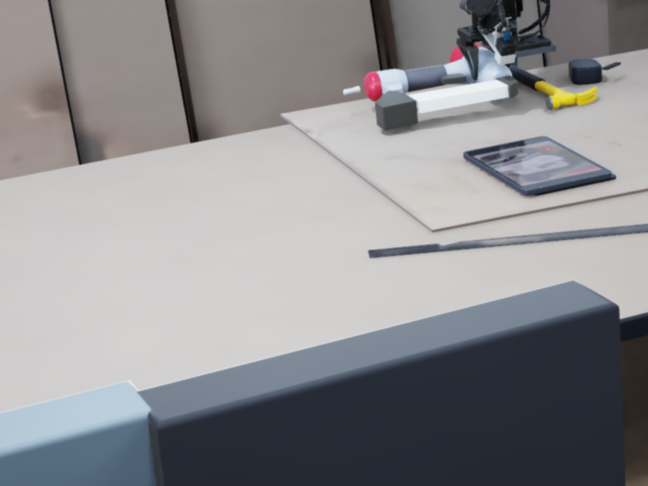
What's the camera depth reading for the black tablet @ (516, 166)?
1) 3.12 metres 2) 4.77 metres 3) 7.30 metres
1
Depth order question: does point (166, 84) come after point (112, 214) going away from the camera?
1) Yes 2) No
1
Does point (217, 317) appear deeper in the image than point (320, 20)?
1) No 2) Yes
1
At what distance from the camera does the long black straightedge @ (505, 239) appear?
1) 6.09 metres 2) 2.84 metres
2
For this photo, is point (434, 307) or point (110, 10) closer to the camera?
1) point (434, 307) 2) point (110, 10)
1
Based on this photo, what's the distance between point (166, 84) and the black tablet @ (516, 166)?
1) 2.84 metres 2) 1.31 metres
2
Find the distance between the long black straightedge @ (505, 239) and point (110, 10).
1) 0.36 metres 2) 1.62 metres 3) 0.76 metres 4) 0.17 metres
2
